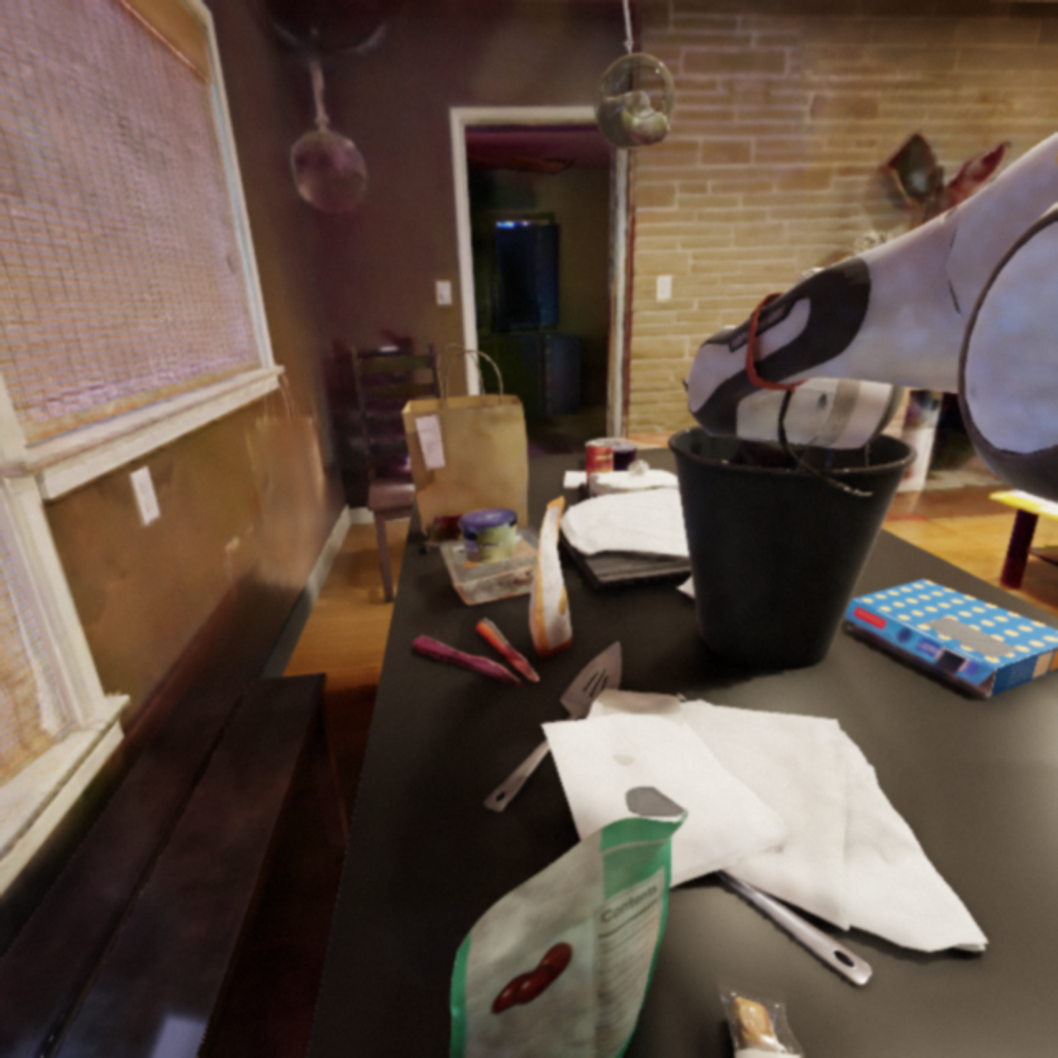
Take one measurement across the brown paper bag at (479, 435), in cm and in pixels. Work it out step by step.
Physical size ≈ 21.9 cm
Endpoints: (408, 445), (525, 430)
Size in pixels = √((525 - 408)² + (445 - 430)²) = 118 px
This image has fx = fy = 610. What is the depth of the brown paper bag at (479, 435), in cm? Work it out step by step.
Depth = focal length × physical size / size in pixels = 610 × 21.9 / 118 = 113.2 cm
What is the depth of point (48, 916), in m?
0.814
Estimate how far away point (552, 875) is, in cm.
27.7
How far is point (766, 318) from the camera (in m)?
0.444
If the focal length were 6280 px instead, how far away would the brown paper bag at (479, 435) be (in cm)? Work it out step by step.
Depth = focal length × physical size / size in pixels = 6280 × 21.9 / 118 = 1165.5 cm
